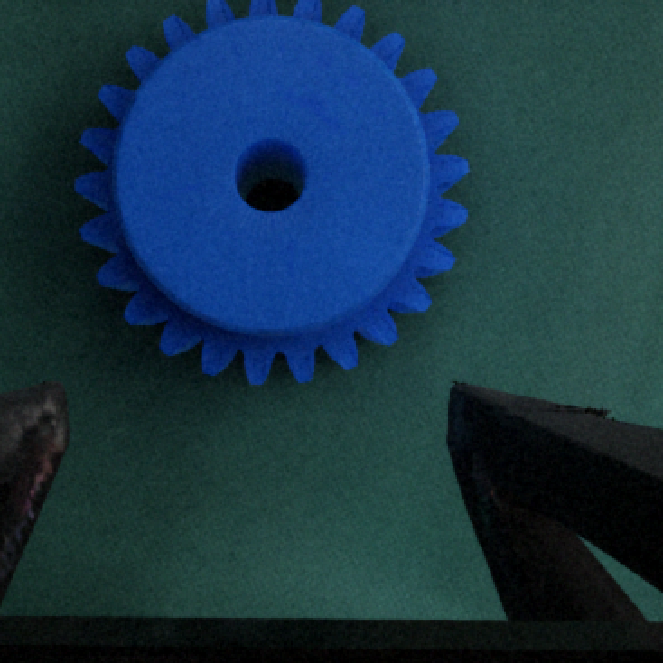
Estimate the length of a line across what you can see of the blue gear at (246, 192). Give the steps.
True span ≈ 7.5 cm
Edge pixels: (75, 192), (443, 192)
Apparent span = 443 - 75 = 368 px
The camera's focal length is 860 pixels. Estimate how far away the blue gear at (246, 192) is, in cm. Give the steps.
Distance from the camera = focal length · true span / apparent span = 860 · 7.5 / 368 = 17.5 cm
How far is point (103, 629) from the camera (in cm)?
7.4
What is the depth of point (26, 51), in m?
0.206
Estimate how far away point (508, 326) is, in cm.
20.7
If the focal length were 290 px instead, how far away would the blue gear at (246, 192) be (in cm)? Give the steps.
Distance from the camera = focal length · true span / apparent span = 290 · 7.5 / 368 = 5.9 cm
